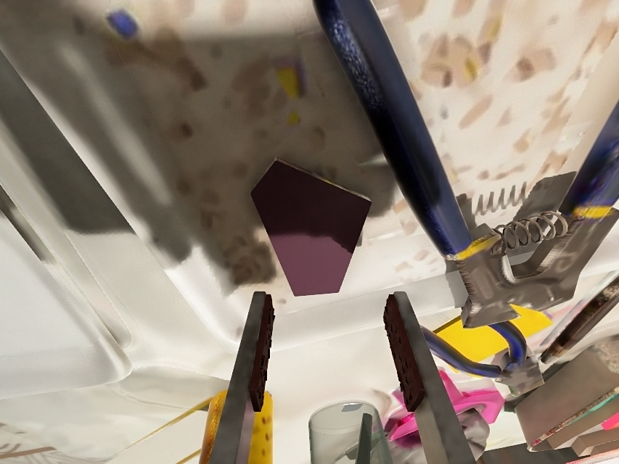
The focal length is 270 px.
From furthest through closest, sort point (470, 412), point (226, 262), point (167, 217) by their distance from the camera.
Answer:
1. point (470, 412)
2. point (226, 262)
3. point (167, 217)

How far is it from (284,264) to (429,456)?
0.095 m

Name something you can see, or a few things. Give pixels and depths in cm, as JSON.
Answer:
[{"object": "blue-handled pliers", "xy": [521, 366], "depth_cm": 23.0}, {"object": "blue-handled tile nippers", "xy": [605, 181], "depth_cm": 11.1}, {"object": "glass cutter", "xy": [611, 296], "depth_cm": 19.6}, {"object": "dark tile shard", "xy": [292, 209], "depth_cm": 12.5}]

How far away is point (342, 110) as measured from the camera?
10.7 cm

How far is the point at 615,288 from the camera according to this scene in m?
0.194

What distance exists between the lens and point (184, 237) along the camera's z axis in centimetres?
12.5

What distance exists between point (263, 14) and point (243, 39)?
10 millimetres

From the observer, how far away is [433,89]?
10.6cm

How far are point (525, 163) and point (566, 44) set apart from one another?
0.048 meters

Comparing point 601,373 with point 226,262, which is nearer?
point 226,262

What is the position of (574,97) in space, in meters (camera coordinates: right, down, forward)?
(0.113, -0.058, 0.113)

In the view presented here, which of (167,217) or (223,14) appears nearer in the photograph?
(223,14)

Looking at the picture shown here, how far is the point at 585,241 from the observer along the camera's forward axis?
12.7 cm

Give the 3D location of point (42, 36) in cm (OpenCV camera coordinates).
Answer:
(-7.8, -5.7, 7.8)

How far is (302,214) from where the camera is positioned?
127 millimetres

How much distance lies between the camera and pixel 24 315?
0.153 metres

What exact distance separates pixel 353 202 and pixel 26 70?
0.119 meters

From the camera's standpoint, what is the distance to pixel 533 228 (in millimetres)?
153
